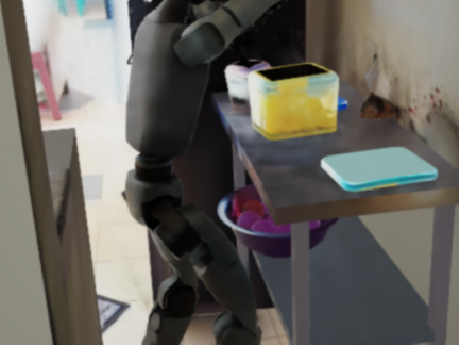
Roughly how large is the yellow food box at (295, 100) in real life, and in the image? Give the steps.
Physical size ≈ 21.1 cm
Edges: (250, 107), (337, 94)
Apparent size = √((337 − 250)² + (107 − 94)²) = 88 px
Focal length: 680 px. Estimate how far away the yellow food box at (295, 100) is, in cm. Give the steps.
Distance = focal length × physical size ÷ apparent size = 680 × 21.1 ÷ 88 = 163.0 cm
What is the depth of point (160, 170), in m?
1.521
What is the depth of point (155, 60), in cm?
140.6
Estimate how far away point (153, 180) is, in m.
1.524
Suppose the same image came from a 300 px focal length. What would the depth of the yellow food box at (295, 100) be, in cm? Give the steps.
Distance = focal length × physical size ÷ apparent size = 300 × 21.1 ÷ 88 = 71.9 cm
